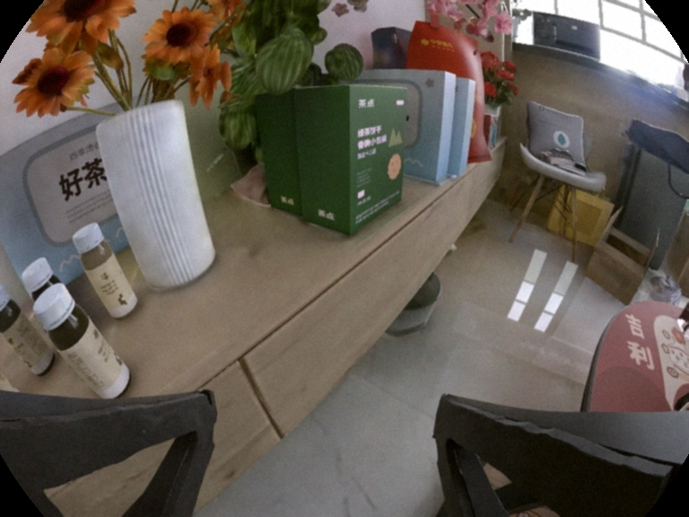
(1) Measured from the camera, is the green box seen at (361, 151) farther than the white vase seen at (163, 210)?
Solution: Yes.
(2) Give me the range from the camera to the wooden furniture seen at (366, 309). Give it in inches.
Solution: Roughly 16.4in.
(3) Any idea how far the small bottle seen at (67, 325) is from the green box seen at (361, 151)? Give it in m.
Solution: Around 0.331m, point to point.
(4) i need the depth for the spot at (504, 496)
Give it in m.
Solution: The spot at (504, 496) sits about 0.188m away.
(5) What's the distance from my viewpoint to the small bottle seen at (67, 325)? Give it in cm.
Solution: Its depth is about 11.2cm.
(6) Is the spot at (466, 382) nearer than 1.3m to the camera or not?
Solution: Yes.
